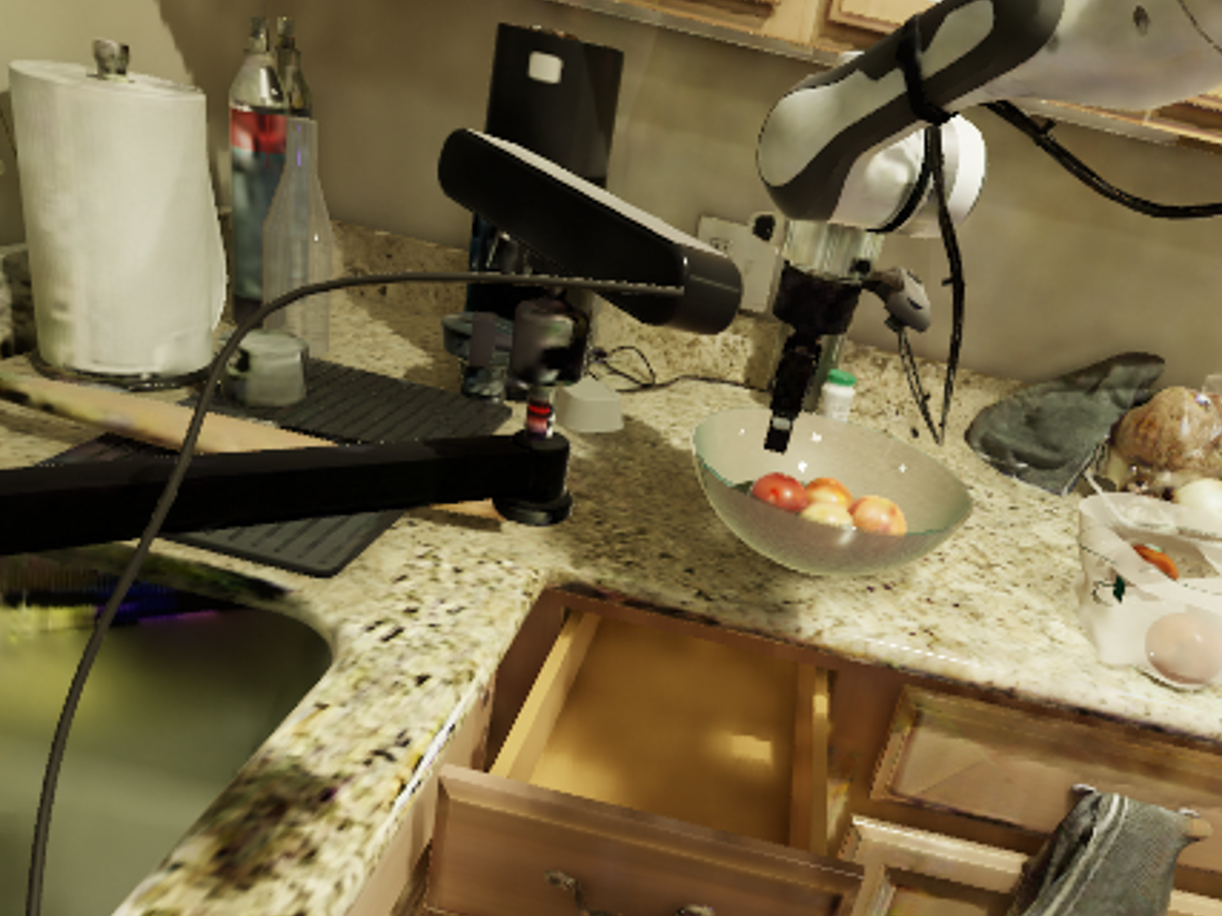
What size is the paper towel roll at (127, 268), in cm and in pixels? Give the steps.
True size ≈ 28.9 cm
Edges: (107, 80), (140, 380)
Size in the image = sqrt((140 - 107)^2 + (380 - 80)^2) = 302 px
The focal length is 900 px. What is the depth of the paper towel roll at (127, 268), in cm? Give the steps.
Distance = focal length * true size / size in the image = 900 * 28.9 / 302 = 86.1 cm
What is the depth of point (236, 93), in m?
1.055
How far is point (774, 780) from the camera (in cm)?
85.8
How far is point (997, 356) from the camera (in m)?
1.361
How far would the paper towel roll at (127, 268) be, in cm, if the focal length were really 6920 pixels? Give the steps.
Distance = focal length * true size / size in the image = 6920 * 28.9 / 302 = 662.2 cm
